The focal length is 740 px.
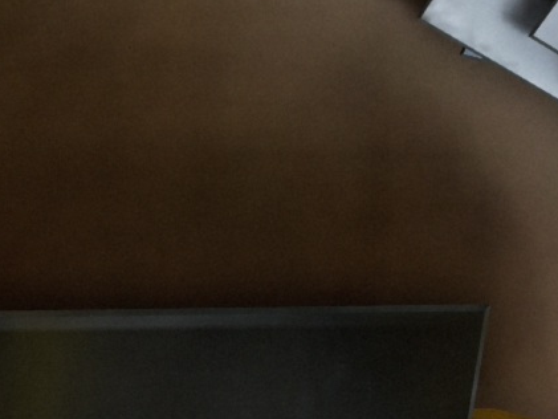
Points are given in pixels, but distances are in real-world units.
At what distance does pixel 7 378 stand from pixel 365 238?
4.5cm

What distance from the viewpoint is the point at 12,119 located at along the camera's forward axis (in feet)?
0.275

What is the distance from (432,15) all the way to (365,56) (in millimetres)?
14

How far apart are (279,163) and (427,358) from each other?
28 mm

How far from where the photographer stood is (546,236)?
0.310 feet

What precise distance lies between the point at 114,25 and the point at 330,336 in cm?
4.1

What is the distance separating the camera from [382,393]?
0.281ft

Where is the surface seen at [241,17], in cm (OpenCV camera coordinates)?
(-0.4, -2.1, 8.0)

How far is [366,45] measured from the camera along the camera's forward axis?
0.269 feet

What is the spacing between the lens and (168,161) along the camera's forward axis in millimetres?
87

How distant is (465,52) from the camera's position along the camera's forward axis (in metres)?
0.075

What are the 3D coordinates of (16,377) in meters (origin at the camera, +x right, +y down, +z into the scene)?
(-0.030, 0.019, 0.083)

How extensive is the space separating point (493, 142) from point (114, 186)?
4.5 centimetres

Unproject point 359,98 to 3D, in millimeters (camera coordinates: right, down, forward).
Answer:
(9, -13, 85)

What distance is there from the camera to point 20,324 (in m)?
0.079

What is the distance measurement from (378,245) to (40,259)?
0.139 feet

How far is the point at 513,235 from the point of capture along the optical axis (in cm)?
9.4

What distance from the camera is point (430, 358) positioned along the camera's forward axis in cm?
8.4
